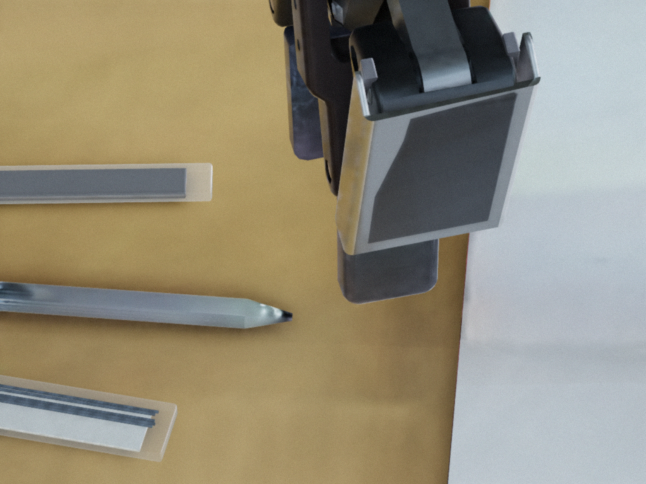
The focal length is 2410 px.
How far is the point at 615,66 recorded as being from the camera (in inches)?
26.16

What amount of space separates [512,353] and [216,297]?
0.08m

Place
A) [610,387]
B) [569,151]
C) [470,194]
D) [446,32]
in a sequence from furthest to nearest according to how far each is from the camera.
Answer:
[569,151] → [610,387] → [470,194] → [446,32]

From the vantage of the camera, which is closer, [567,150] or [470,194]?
[470,194]

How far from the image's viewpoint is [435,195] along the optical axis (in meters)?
0.47

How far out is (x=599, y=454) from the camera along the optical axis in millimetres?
572

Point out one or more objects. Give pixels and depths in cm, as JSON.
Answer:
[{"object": "pen", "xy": [214, 309], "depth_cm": 61.8}, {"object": "flat rectangular strip", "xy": [61, 406], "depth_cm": 59.9}]

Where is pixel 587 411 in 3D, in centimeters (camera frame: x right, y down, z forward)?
(6.4, 4.1, 58.1)

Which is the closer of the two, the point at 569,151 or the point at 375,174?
the point at 375,174

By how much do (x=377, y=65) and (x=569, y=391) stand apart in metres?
0.17

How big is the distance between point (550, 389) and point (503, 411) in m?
0.01

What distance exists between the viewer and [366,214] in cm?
47.3

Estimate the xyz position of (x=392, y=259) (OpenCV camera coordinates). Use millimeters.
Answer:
(15, 4, 529)

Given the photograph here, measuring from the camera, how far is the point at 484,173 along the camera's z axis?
469mm

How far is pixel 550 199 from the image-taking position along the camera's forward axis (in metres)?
0.63

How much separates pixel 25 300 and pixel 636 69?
180 mm

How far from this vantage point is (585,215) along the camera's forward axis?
2.052 feet

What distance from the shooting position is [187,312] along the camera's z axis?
618 mm
